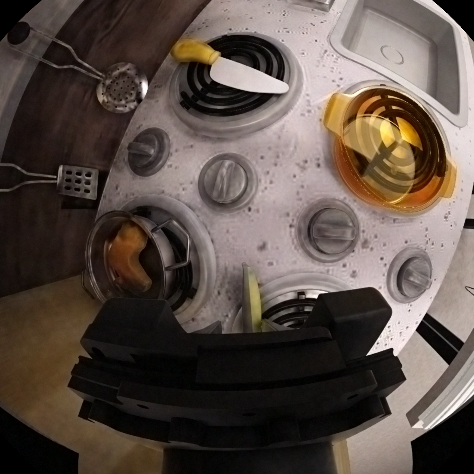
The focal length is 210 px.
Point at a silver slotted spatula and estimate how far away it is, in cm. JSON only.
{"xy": [95, 177], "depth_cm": 16.9}
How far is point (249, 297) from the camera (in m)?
0.151
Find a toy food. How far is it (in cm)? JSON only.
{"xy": [130, 242], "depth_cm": 16.1}
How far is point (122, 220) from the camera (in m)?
0.182
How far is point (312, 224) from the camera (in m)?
0.159
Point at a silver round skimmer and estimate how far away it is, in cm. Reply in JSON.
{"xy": [135, 95], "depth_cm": 16.2}
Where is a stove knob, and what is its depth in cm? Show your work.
Pixel: (229, 183)
Opposite edges: (210, 197), (240, 166)
Size in the image = sqrt((240 - 210)**2 + (197 - 166)**2) = 43 px
Physical size ~ 3.5 cm
Distance from the camera = focal length * physical size / size in the image = 210 * 3.5 / 43 = 17.1 cm
